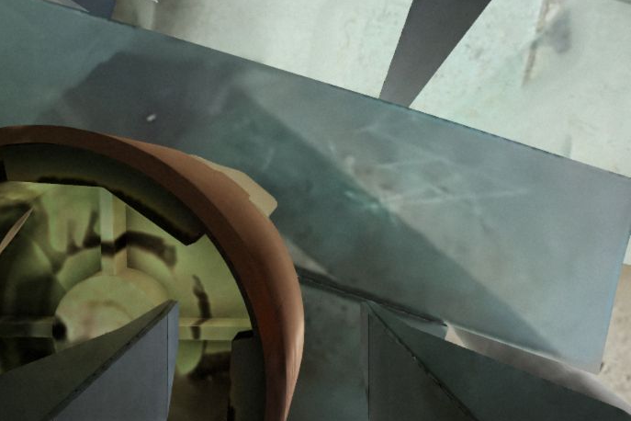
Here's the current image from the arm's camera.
Operator: Report pixel (186, 273)'s offset above or below the gripper's aim line in the gripper's frame. Answer in mm. Use a full sentence.
Robot: Looking through the wrist camera, the vertical separation between the gripper's forward line and pixel (186, 273) is 11 millimeters up.
Operator: Report pixel (208, 370)'s offset above or below the gripper's aim line in the gripper's frame. Answer in mm. Use a full sentence.
Robot: Looking through the wrist camera, the vertical separation between the gripper's forward line and pixel (208, 370) is 24 millimeters down.
Operator: In the direction the gripper is pointing, how far off is pixel (50, 342)? Answer in mm. Use a full sentence.
Robot: In the pointing direction, the distance still to close between the jaws and pixel (50, 342) is 63 millimeters.
Operator: remaining fingertip advance to pixel (208, 370)? Answer in mm. Use a full sentence.
Robot: Only counting the approach direction, pixel (208, 370) is forward of the fingertip plane by 55 millimeters.
